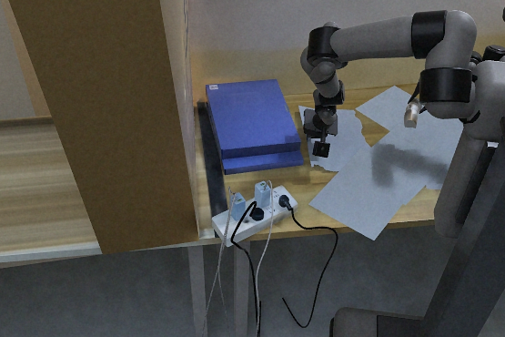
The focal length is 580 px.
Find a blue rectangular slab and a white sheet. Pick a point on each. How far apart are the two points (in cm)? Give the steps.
Blue rectangular slab: pixel (235, 119), depth ~ 173.4 cm
White sheet: pixel (365, 195), depth ~ 163.5 cm
Offset in the image plane ~ 44.1 cm
Depth offset = 173.4 - 163.5 = 9.9 cm
Distance = sqrt(offset in the image plane**2 + depth offset**2) = sqrt(44.1**2 + 9.9**2) = 45.2 cm
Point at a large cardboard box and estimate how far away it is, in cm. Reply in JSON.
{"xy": [114, 96], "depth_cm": 111.5}
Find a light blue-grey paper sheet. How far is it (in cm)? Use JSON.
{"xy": [395, 148], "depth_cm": 178.7}
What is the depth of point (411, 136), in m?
1.83
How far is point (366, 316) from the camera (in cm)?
194.2
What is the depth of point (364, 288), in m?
2.27
